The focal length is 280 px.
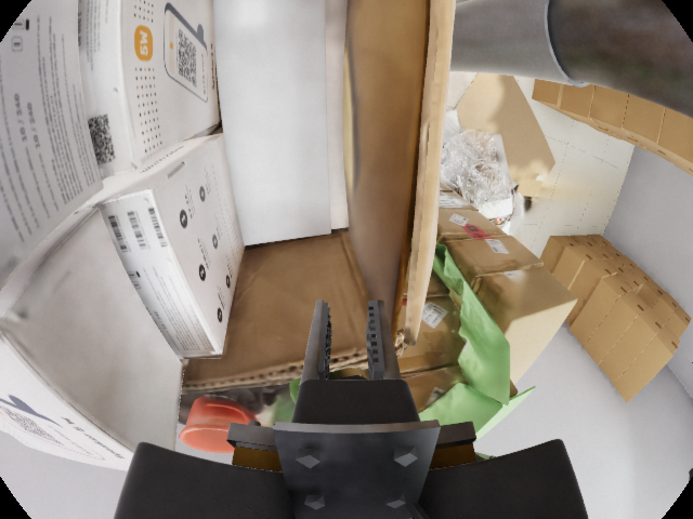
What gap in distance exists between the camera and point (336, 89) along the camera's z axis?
223mm

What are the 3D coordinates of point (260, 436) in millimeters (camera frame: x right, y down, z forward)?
(-25, 52, 69)

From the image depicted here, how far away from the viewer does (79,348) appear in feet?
0.228

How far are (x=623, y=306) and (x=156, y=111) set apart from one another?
6.912ft

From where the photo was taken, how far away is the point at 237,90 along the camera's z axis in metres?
0.201

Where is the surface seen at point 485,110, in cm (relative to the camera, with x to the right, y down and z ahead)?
(66.5, -71.2, 110.3)

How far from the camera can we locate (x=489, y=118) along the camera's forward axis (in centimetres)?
113.0

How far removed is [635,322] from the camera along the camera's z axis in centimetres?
103.0

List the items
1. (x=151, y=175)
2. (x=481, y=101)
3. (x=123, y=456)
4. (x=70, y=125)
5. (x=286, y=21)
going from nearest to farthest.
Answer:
1. (x=70, y=125)
2. (x=123, y=456)
3. (x=151, y=175)
4. (x=286, y=21)
5. (x=481, y=101)

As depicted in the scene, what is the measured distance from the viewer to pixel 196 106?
16.2cm

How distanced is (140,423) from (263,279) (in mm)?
183

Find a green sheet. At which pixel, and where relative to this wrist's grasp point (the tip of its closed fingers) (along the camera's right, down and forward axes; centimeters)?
(478, 367), offset (21.6, 15.0, 27.3)

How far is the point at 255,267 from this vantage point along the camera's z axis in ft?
0.922

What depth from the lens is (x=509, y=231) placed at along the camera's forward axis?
1392 millimetres

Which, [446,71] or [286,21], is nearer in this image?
[446,71]

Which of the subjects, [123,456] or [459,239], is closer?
[123,456]

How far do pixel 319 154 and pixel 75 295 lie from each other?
0.230 meters

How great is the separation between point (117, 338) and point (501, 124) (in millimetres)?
1563
